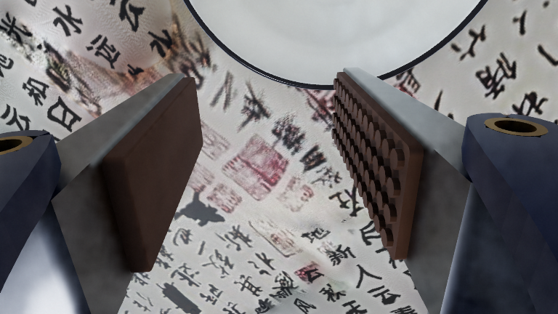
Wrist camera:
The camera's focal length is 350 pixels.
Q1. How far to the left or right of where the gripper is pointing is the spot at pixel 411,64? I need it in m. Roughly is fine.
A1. Maybe 0.05 m right.

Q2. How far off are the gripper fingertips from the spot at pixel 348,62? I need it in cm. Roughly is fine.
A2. roughly 6 cm

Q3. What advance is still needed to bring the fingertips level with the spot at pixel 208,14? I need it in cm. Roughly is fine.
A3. 5 cm from the fingertips.

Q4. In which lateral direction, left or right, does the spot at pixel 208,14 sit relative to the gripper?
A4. It's left for the spot at pixel 208,14.

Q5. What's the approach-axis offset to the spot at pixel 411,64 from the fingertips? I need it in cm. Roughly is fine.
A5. 3 cm from the fingertips.

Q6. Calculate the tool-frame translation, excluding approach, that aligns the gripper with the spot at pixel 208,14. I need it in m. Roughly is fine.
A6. You'd move 0.02 m left and 0.02 m up.

